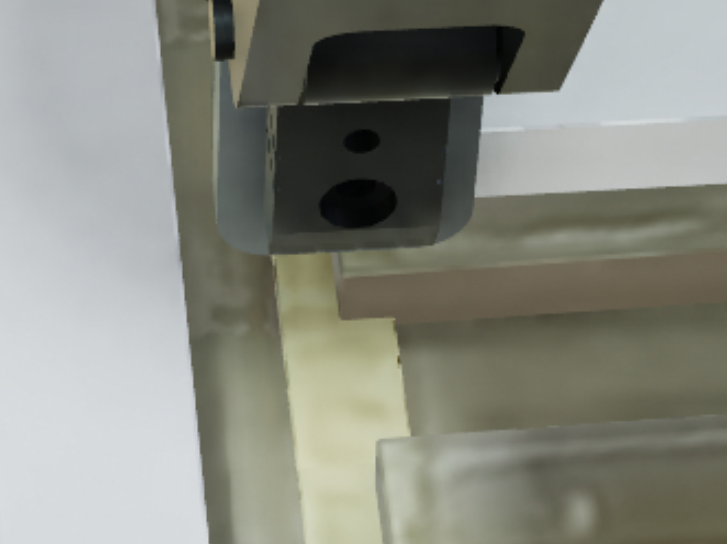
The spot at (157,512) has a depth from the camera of 0.47 metres.
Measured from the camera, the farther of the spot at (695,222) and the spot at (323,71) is the spot at (695,222).
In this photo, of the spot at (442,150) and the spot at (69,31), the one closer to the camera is the spot at (442,150).
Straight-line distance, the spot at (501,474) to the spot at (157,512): 0.04 metres.
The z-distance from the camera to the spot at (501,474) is 0.48 metres.
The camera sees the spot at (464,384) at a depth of 0.50 metres.
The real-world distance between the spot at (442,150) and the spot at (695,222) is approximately 0.15 metres.
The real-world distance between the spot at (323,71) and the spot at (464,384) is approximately 0.19 metres.
